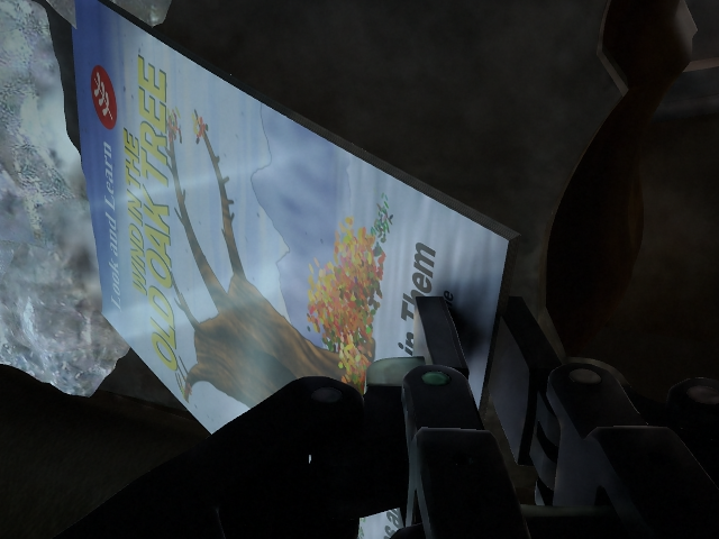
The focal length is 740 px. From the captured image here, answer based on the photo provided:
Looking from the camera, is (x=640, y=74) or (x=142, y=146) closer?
(x=142, y=146)

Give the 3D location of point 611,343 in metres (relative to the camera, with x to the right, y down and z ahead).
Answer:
(0.267, 0.078, 0.788)

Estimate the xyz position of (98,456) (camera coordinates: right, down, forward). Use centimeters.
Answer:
(-12.3, 8.8, 35.0)

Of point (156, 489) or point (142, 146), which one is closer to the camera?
point (156, 489)

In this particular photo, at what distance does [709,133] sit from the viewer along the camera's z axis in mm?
755

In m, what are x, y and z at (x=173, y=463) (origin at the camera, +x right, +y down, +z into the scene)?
(-0.025, 0.027, 0.102)

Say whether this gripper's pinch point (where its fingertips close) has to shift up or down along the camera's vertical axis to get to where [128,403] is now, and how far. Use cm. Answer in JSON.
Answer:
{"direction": "down", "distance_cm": 5.9}

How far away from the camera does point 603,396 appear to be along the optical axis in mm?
121

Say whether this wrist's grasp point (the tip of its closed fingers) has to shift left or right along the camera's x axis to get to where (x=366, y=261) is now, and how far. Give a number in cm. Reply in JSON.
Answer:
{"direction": "left", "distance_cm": 2.3}

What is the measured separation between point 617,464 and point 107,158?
0.831 ft

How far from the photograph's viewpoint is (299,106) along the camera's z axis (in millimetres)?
277

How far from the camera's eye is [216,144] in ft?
0.735

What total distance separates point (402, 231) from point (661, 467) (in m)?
0.087

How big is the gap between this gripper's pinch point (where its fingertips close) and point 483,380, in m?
0.011

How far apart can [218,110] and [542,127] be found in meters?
0.106

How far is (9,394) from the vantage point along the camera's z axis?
15.54 inches

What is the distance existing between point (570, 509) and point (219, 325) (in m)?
0.180

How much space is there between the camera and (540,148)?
0.250 meters

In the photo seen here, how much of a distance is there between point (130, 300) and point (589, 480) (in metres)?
0.252

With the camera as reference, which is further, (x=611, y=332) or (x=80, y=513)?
(x=611, y=332)

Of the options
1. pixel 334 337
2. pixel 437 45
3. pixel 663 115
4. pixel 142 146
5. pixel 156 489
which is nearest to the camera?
pixel 156 489

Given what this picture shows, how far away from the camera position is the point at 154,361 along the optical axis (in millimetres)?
320

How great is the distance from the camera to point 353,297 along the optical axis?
0.639 ft

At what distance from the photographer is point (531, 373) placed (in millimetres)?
136

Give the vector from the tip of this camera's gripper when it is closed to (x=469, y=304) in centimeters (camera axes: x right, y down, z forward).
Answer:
(-0.1, -0.9, -1.1)

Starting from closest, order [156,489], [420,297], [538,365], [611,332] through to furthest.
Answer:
[156,489]
[538,365]
[420,297]
[611,332]

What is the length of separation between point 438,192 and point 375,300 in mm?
38
